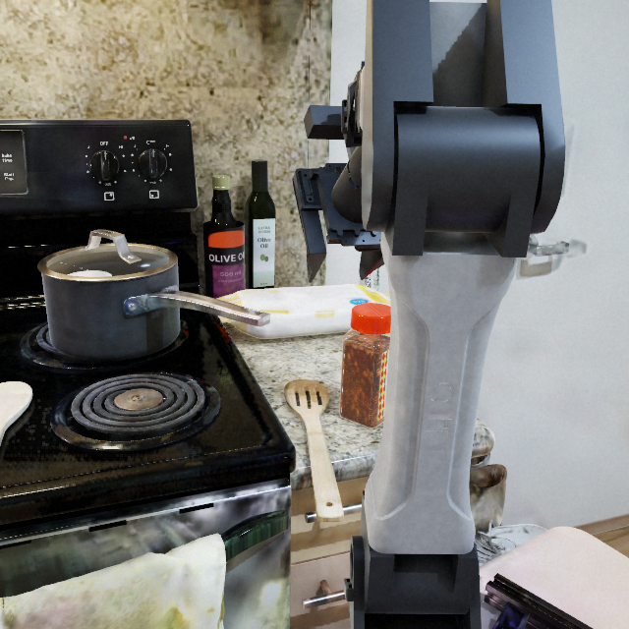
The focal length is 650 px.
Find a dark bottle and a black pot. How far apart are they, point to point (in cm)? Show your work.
Dark bottle: pixel (223, 281), depth: about 115.5 cm
Black pot: pixel (115, 309), depth: about 80.9 cm
Offset across the image: about 10.0 cm
Depth offset = 115.5 - 80.9 = 34.6 cm
Straight-line distance = sqrt(offset across the image^2 + depth offset^2) = sqrt(10.0^2 + 34.6^2) = 36.0 cm
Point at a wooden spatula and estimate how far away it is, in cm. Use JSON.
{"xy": [323, 486], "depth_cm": 69.5}
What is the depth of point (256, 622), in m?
0.716
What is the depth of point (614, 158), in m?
1.495
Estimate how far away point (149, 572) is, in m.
0.594
